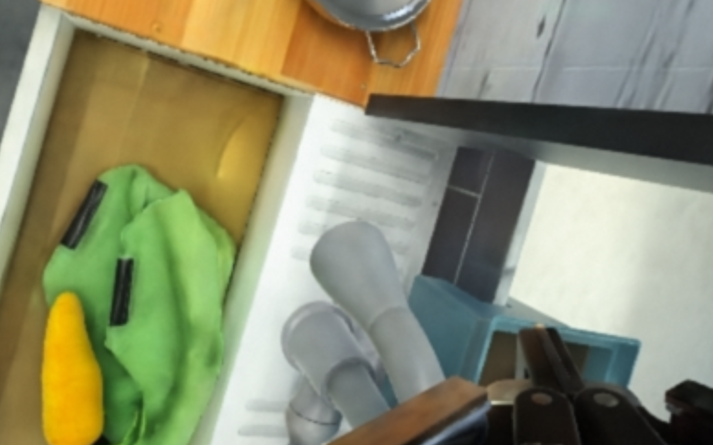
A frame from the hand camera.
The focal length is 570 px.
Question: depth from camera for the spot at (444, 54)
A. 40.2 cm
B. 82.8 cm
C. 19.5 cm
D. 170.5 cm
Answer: A

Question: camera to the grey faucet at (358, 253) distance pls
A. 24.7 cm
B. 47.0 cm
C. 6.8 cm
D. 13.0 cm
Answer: A

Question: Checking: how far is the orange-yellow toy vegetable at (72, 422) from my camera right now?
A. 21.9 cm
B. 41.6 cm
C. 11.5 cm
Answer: B

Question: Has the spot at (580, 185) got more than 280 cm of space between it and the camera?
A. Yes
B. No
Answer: B

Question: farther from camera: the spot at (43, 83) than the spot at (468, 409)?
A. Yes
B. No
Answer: A

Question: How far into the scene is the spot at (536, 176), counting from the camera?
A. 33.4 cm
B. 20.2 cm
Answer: A

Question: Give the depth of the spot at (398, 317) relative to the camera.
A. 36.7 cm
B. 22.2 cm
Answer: B

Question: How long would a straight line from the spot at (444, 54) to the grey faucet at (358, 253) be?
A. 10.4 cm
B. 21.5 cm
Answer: B

